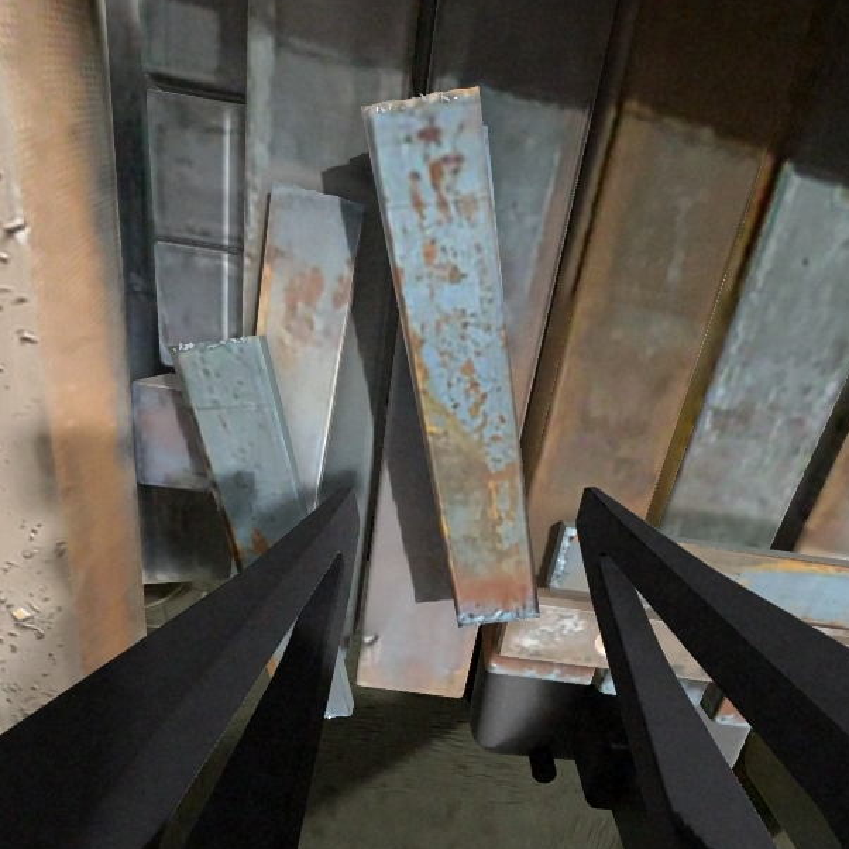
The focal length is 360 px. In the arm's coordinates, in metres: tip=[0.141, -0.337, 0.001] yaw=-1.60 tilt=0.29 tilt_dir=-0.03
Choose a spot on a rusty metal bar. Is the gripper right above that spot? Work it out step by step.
Rusty metal bar: at (456, 381)
Spot straight below the gripper: (461, 424)
Gap right in the image ≈ -0.003 m
Gap up in the image ≈ 0.020 m
Image right, in the arm's axes = (cos(yaw), sin(yaw)) = (cos(-1.60), sin(-1.60)) = (-0.029, -1.000)
Image up, in the arm's axes = (-sin(yaw), cos(yaw)) = (1.000, -0.029)
Move = gap right · image right + gap up · image up = -0.003 · (-0.029, -1.000) + 0.020 · (1.000, -0.029) = (0.020, 0.002) m
New position = tip + move = (0.141, -0.337) + (0.020, 0.002) = (0.161, -0.335) m
Distance to move = √(0.020² + 0.002²) = 0.02010 m
Lined up (within 0.02 m)? 0.02010 ≥ 0.02, so no
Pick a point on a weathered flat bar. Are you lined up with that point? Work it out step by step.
Weathered flat bar: at (236, 377)
Spot straight below the gripper: (461, 424)
Gap right in the image ≈ -0.105 m
Gap up in the image ≈ 0.019 m
Image right, in the arm's axes = (cos(yaw), sin(yaw)) = (cos(-1.60), sin(-1.60)) = (-0.029, -1.000)
Image up, in the arm's axes = (-sin(yaw), cos(yaw)) = (1.000, -0.029)
Move = gap right · image right + gap up · image up = -0.105 · (-0.029, -1.000) + 0.019 · (1.000, -0.029) = (0.022, 0.104) m
New position = tip + move = (0.141, -0.337) + (0.022, 0.104) = (0.163, -0.233) m
Distance to move = √(0.022² + 0.104²) = 0.106 m
Lined up (within 0.02 m)? 0.106 ≥ 0.02, so no
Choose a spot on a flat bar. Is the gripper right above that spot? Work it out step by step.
Flat bar: at (291, 318)
Spot straight below the gripper: (461, 424)
Gap right in the image ≈ -0.079 m
Gap up in the image ≈ 0.046 m
Image right, in the arm's axes = (cos(yaw), sin(yaw)) = (cos(-1.60), sin(-1.60)) = (-0.029, -1.000)
Image up, in the arm's axes = (-sin(yaw), cos(yaw)) = (1.000, -0.029)
Move = gap right · image right + gap up · image up = -0.079 · (-0.029, -1.000) + 0.046 · (1.000, -0.029) = (0.048, 0.078) m
New position = tip + move = (0.141, -0.337) + (0.048, 0.078) = (0.189, -0.259) m
Distance to move = √(0.048² + 0.078²) = 0.092 m
Lined up (within 0.02 m)? 0.092 ≥ 0.02, so no
